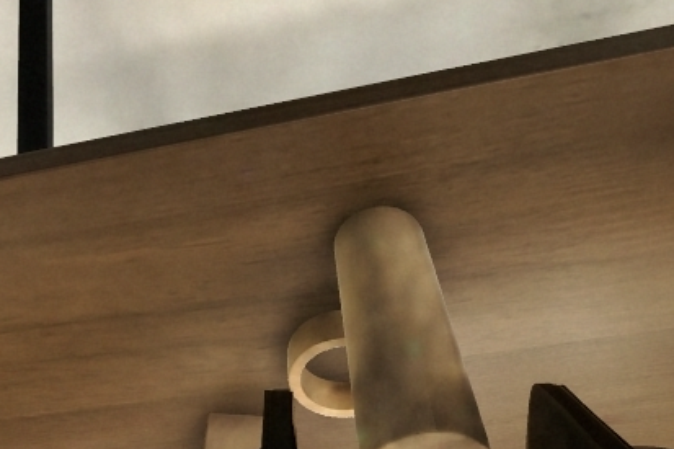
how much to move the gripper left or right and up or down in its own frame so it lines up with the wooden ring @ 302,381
You'd move 0.022 metres to the left and 0.024 metres down.
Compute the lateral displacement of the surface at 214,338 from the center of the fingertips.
0.054 metres to the left, approximately.
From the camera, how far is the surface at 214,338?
0.250 metres from the camera.
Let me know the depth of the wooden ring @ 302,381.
The wooden ring @ 302,381 sits about 0.248 metres away.
